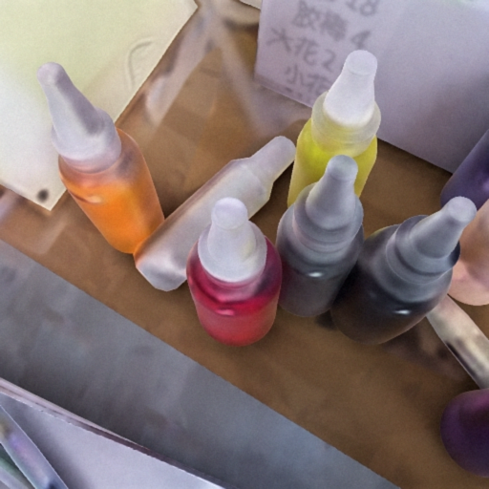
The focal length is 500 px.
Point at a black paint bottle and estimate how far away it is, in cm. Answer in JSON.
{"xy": [379, 296], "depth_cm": 16.7}
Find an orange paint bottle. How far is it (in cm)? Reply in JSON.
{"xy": [105, 200], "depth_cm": 18.3}
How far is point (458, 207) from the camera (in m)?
0.127
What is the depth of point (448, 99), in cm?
21.8
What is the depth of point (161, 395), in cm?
21.2
